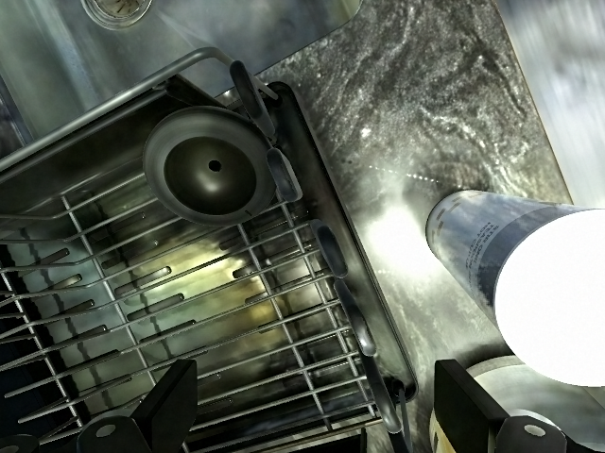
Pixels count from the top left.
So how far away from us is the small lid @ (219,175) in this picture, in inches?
9.7 inches
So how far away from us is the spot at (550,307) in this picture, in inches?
5.6 inches
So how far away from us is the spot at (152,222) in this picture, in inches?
13.7 inches
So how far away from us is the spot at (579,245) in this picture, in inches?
5.3 inches
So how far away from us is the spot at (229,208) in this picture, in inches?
9.8 inches
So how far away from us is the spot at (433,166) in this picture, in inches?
12.1 inches
